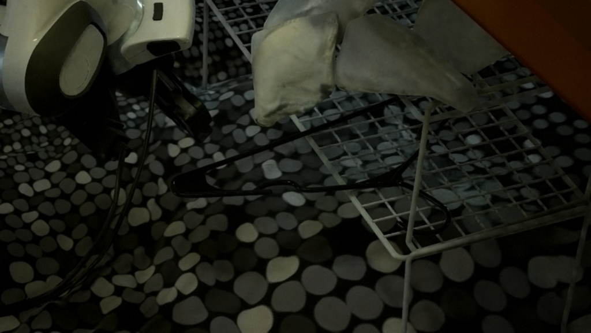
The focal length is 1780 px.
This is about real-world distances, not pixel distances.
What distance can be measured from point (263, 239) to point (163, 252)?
0.12 metres

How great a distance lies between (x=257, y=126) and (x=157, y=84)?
0.47 meters

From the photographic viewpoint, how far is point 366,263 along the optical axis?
2.07 meters

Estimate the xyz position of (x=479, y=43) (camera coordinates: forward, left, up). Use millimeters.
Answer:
(1811, -187, 125)

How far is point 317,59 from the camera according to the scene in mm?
1776

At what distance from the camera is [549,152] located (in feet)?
7.44

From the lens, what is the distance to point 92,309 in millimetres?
2000

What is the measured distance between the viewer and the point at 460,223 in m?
2.12

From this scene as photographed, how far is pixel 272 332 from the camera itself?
198.8 cm

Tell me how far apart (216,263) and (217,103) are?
321mm

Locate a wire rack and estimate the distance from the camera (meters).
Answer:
(567, 179), 2.001 meters

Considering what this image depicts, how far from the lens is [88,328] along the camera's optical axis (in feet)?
6.49

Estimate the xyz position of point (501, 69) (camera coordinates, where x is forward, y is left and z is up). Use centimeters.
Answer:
(240.2, -27.8, 13.1)

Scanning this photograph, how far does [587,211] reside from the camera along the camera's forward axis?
1.96 metres

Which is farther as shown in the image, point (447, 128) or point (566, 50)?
point (447, 128)

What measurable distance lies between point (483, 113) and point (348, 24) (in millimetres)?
602

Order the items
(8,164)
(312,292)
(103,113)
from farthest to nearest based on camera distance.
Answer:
(8,164) > (312,292) > (103,113)

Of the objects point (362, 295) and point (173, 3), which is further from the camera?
point (362, 295)

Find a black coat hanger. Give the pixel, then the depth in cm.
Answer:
[201,188], 192.5 cm
